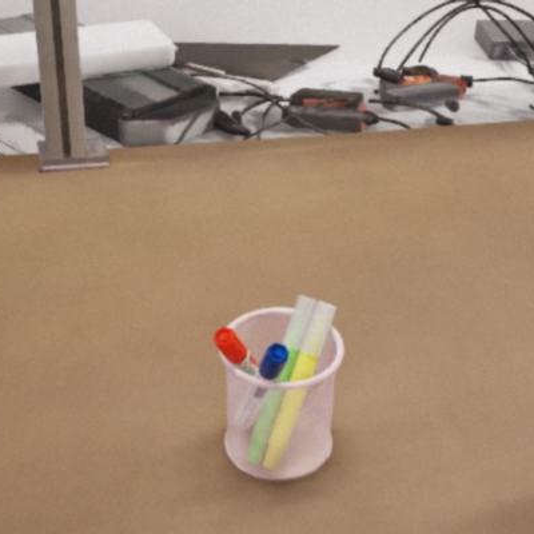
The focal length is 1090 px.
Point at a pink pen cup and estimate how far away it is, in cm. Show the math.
Pixel: (274, 422)
Opposite edges: (227, 408), (332, 401)
Apparent size = √((332 - 227)² + (408 - 401)²) = 105 px
Physical size ≈ 7.7 cm
Distance = focal length × physical size / apparent size = 1090 × 7.7 / 105 = 79.9 cm
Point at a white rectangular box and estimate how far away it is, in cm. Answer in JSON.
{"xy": [131, 48], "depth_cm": 125.6}
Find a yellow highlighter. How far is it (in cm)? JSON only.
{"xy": [315, 345], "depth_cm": 79.8}
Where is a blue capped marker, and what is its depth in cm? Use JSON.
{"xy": [270, 370], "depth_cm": 73.5}
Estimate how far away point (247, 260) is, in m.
1.036
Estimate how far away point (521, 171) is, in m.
1.230
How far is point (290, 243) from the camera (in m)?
1.067
